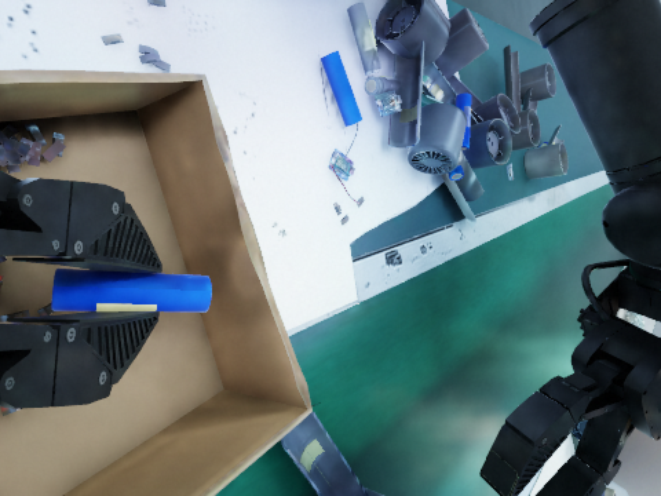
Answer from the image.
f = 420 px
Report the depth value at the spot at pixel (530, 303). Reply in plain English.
Roughly 842 mm from the viewpoint.
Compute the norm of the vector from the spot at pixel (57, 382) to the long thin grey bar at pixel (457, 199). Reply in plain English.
Straight line: 524 mm.
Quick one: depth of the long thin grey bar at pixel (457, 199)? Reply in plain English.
Approximately 569 mm.
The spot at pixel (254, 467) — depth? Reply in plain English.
I'd estimate 334 mm.
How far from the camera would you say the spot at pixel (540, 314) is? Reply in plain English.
It's roughly 882 mm from the lens.
